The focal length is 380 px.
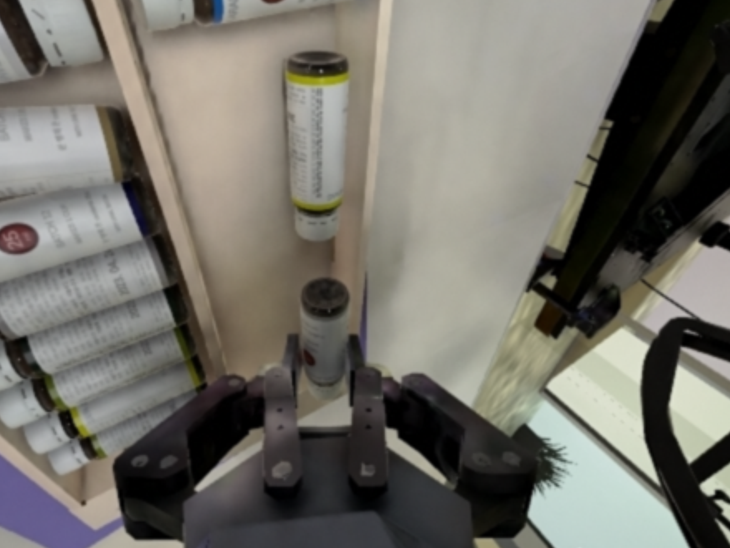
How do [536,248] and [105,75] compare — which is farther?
[536,248]

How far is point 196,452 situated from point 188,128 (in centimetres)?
12.4

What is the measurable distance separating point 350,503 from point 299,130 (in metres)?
0.129

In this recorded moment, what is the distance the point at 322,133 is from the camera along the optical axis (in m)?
0.147

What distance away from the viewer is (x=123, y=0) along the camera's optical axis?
0.349 ft

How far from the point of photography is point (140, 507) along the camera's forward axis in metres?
0.110

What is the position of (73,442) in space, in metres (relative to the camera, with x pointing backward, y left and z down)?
(-0.171, 0.143, 0.082)

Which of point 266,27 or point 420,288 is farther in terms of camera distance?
point 420,288

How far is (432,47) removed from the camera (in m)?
0.189

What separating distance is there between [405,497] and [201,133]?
0.475ft

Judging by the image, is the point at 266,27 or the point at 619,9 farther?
the point at 619,9

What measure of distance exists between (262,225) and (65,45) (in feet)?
0.350

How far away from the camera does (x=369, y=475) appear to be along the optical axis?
0.111m

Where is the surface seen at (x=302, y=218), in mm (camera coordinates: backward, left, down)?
(-177, 31, -26)

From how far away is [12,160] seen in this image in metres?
0.092

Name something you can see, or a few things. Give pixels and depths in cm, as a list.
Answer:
- small bottle (326, 352): 19.1 cm

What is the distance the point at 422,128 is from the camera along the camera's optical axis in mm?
218

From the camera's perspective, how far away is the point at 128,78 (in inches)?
3.87
